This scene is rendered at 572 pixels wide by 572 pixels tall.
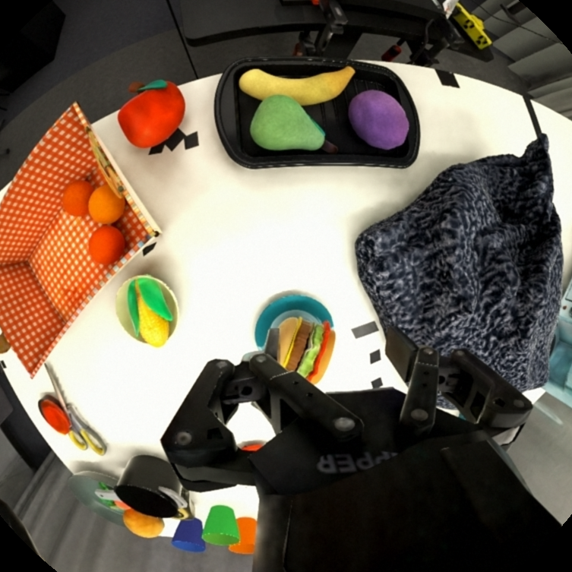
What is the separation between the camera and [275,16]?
0.20 metres

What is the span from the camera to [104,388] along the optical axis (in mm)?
301

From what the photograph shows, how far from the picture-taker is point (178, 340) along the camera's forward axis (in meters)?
0.30

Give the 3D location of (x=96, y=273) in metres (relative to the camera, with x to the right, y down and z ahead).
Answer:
(-0.248, -0.015, 0.266)

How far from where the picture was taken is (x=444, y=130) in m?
0.28

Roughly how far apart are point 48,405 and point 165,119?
1.617ft

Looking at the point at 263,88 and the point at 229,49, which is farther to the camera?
the point at 229,49

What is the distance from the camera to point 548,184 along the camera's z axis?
0.570 feet

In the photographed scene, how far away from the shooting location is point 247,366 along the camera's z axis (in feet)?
0.40

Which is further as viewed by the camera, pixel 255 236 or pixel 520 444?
pixel 520 444

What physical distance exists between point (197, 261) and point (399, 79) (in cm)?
36.2

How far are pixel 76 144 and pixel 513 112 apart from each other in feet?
2.50

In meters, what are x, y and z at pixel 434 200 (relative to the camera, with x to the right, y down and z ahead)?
(0.174, -0.099, 0.249)

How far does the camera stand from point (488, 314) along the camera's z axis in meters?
0.23

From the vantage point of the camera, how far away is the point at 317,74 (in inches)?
9.61

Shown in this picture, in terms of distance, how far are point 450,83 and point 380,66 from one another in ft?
0.56

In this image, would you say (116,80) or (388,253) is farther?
(116,80)
